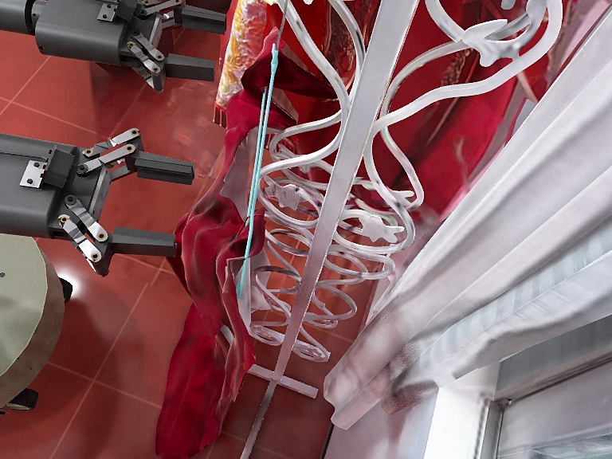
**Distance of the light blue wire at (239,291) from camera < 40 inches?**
Yep.

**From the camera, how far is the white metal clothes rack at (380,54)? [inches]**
Roughly 17.6 inches.

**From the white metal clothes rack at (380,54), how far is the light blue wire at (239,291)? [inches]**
Estimated: 9.5 inches.

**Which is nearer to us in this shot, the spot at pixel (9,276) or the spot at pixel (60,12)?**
The closer one is the spot at pixel (60,12).

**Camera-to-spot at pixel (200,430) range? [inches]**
The camera is 60.6 inches from the spot at pixel (200,430).

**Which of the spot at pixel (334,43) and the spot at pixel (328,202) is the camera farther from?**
The spot at pixel (334,43) is deeper.

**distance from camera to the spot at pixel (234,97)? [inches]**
I'd estimate 27.0 inches.

